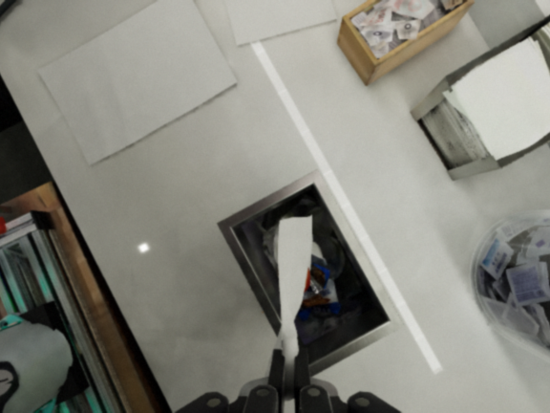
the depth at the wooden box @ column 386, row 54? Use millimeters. 406 millimeters
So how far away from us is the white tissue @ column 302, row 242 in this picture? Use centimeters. 26.1 centimeters
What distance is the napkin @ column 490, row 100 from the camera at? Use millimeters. 339 millimeters
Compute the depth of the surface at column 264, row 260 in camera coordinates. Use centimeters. 74.9 centimeters
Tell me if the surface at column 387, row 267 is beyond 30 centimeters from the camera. yes
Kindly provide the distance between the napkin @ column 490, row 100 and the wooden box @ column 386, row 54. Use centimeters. 15.8 centimeters
